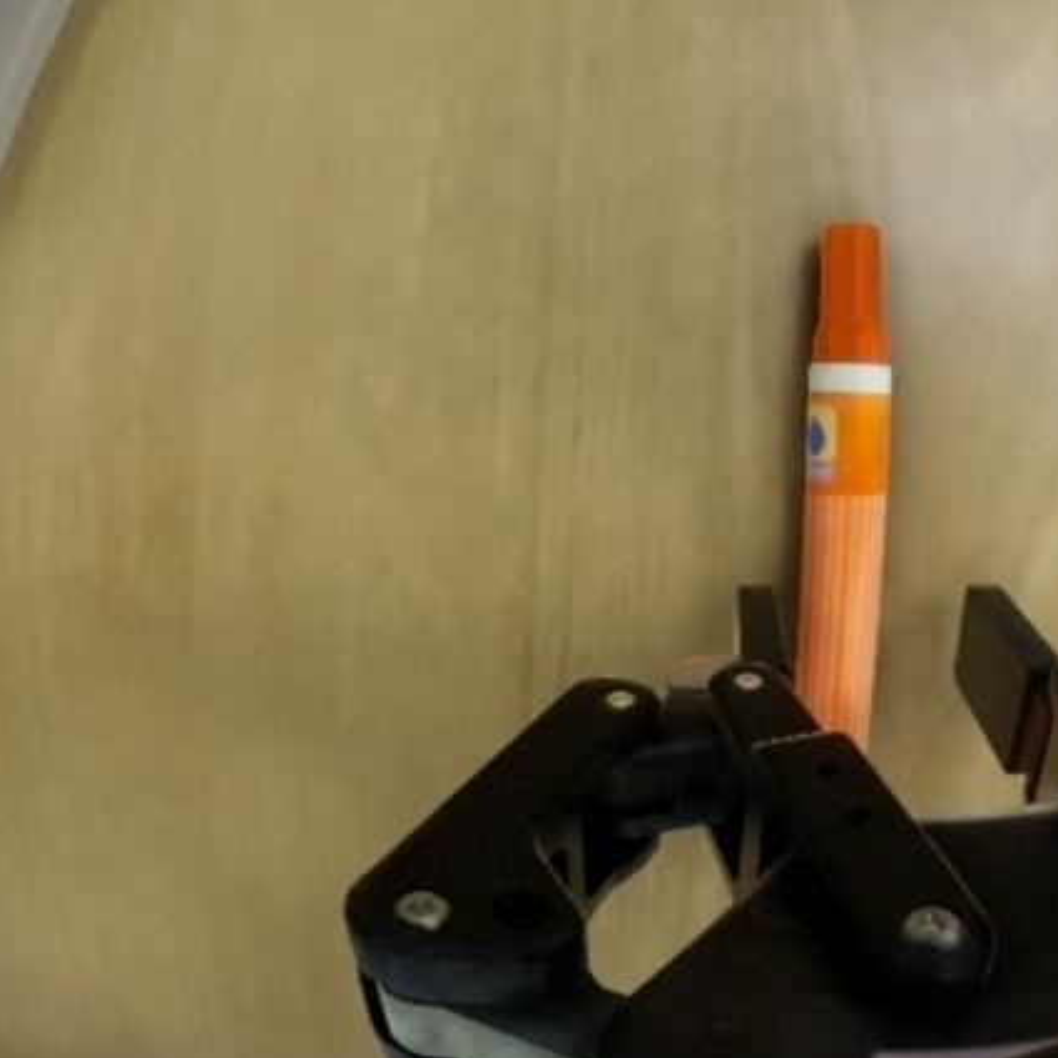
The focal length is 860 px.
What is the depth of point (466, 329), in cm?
17.8
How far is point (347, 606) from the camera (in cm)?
18.0
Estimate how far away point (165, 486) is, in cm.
18.1
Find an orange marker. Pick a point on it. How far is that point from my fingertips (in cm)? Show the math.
Where the fingertips would meet: at (866, 627), depth ≈ 16.6 cm
Orange marker: at (832, 471), depth ≈ 16.1 cm
Forward = object depth - fingertip depth = 16.1 - 16.6 = -0.5 cm
Right of the fingertips ≈ -0.9 cm
Down from the fingertips ≈ -3.2 cm
Total distance = √(forward² + right² + down²) = √((-0.5)² + (-0.9)² + (-3.2)²) = 3.4 cm
